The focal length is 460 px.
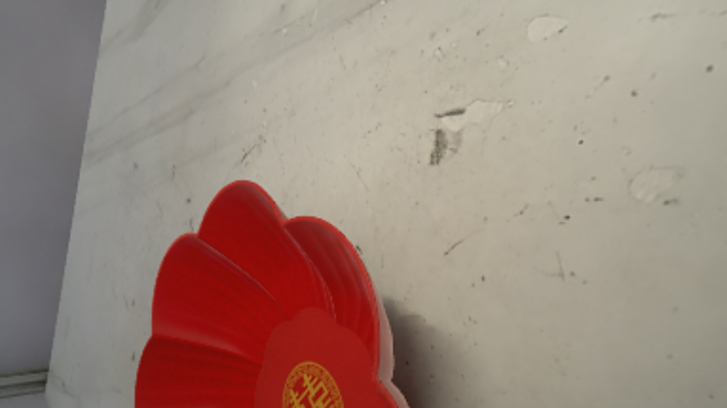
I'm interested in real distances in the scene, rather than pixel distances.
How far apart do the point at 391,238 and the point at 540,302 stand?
0.301 feet

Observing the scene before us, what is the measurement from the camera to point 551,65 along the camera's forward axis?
0.193 meters

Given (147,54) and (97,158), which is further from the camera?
(97,158)

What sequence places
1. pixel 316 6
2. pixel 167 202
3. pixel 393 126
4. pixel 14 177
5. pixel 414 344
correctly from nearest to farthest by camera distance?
pixel 414 344 → pixel 393 126 → pixel 316 6 → pixel 167 202 → pixel 14 177

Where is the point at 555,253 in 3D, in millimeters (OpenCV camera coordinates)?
(81, 21, 180)

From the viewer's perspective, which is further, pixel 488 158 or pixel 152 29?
pixel 152 29

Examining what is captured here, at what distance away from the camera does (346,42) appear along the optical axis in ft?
0.975

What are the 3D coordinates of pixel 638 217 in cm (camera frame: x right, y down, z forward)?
(10.3, 0.5, 15.8)

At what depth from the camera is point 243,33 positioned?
1.285ft

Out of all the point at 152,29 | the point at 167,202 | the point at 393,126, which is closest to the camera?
the point at 393,126

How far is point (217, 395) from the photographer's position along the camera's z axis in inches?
12.49

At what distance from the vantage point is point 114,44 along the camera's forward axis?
618 mm

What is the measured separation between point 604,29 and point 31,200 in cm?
77.1

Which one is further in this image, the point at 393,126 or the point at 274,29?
the point at 274,29

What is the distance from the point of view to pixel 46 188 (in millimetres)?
725

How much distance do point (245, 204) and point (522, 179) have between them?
0.145 meters

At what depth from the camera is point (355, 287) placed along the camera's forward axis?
8.77 inches

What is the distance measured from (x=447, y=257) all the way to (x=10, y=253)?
0.730 m

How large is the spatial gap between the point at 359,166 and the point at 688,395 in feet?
0.648

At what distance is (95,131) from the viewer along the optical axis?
2.121 ft

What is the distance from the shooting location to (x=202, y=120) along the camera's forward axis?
1.414 feet

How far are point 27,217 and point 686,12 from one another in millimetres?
810

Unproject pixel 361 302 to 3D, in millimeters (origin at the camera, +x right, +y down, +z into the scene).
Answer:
(1, 50, 226)
